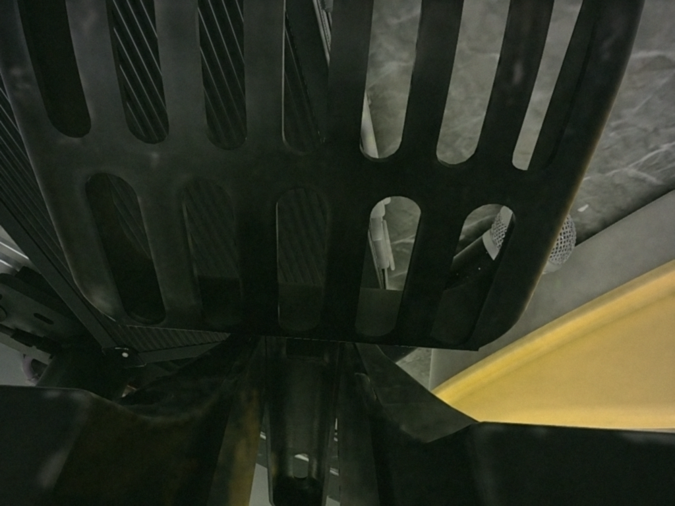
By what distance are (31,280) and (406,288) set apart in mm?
370

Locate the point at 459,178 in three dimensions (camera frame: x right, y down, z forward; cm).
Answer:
(1.9, -1.2, 7.2)

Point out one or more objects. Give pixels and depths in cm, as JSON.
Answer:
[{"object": "black slotted litter scoop", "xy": [53, 111], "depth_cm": 8.2}]

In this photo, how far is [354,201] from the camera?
2.96 inches

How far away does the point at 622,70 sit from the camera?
2.53 inches

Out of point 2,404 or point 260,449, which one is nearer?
point 2,404

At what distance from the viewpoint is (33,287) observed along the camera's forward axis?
35.1cm

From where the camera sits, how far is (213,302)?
10.9 cm

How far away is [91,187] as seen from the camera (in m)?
0.098

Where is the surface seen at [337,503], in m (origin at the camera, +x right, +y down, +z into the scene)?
(0.000, 0.331, 0.602)

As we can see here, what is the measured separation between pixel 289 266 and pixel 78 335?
21.7 cm

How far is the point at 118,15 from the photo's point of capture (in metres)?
0.185

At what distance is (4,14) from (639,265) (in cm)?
30.2

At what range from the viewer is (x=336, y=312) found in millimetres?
92

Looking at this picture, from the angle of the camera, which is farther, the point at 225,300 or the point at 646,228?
the point at 646,228

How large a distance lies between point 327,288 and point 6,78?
0.060 metres

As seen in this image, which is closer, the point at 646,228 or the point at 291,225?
the point at 291,225

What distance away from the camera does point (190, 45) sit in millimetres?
62
